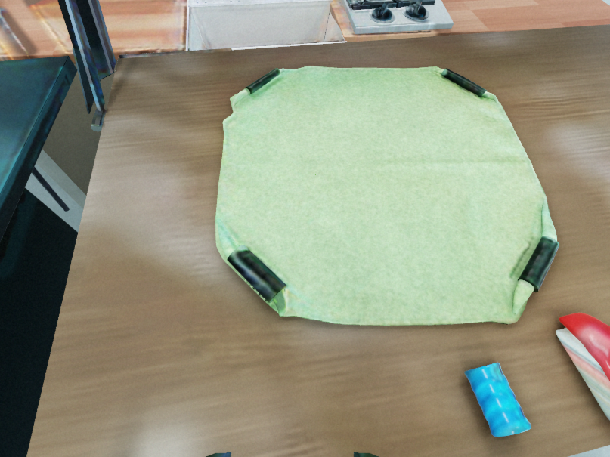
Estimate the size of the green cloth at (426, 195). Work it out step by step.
Physical size ≈ 30.1 cm
Edges: (217, 194), (546, 196)
Size in pixels = √((546 − 217)² + (196 − 194)²) = 329 px
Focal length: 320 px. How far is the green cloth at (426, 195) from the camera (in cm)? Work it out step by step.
Distance = focal length × physical size ÷ size in pixels = 320 × 30.1 ÷ 329 = 29.3 cm
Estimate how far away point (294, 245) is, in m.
0.26
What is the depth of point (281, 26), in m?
0.73
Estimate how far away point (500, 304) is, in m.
0.24
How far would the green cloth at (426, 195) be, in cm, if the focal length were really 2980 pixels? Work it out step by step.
Distance = focal length × physical size ÷ size in pixels = 2980 × 30.1 ÷ 329 = 272.6 cm
